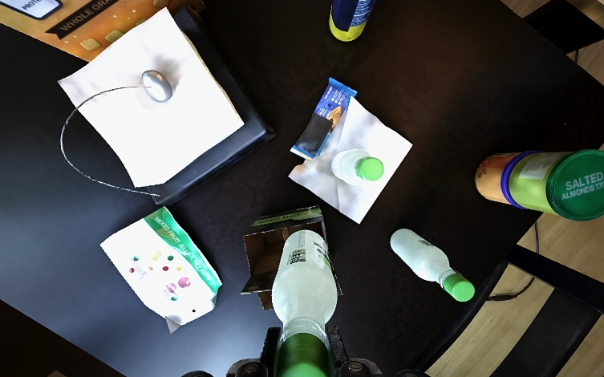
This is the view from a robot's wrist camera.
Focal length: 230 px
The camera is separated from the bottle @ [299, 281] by 15.8 cm.
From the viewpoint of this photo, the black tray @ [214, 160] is 37.9 cm away.
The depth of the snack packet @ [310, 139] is 39.2 cm.
